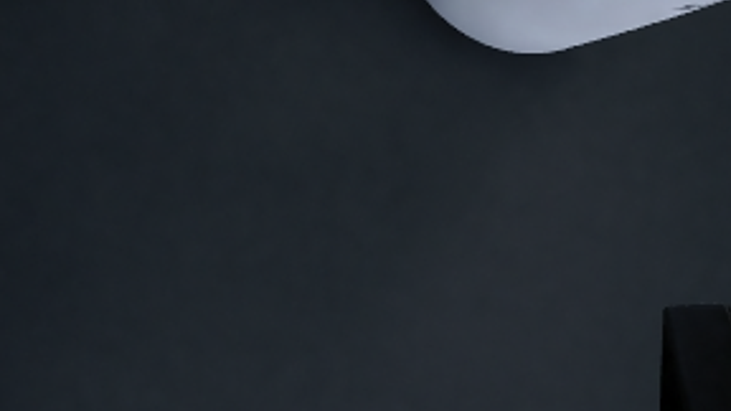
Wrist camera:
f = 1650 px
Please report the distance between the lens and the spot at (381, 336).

0.397 m

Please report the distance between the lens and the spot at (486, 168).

0.411 m

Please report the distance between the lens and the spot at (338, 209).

0.397 m

